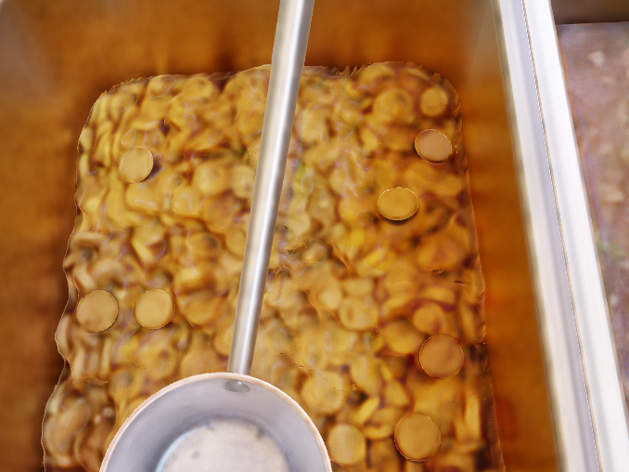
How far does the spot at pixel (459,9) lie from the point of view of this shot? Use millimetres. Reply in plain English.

It's roughly 426 millimetres from the lens.

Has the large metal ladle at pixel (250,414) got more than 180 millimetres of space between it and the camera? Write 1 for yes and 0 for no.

1

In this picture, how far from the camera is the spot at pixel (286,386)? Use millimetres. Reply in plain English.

I'd say 435 millimetres.

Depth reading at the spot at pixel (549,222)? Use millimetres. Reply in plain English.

The spot at pixel (549,222) sits about 313 millimetres away.

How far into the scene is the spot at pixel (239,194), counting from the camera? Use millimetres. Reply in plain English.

It's about 468 millimetres away.

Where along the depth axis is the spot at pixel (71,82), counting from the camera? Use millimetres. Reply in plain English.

It's about 485 millimetres away.

